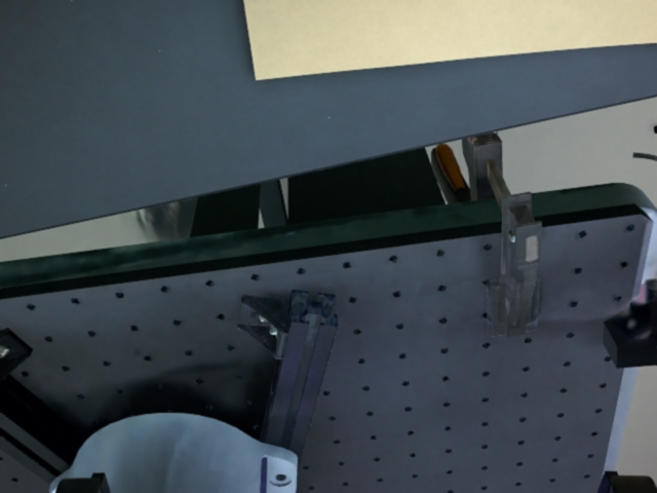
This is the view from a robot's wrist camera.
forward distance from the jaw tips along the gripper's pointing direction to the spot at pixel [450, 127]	26.5 cm
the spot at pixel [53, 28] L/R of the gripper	Left
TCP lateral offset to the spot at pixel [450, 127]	6.5 cm right
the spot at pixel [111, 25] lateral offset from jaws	11.5 cm left
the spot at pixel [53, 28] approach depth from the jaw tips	25.1 cm
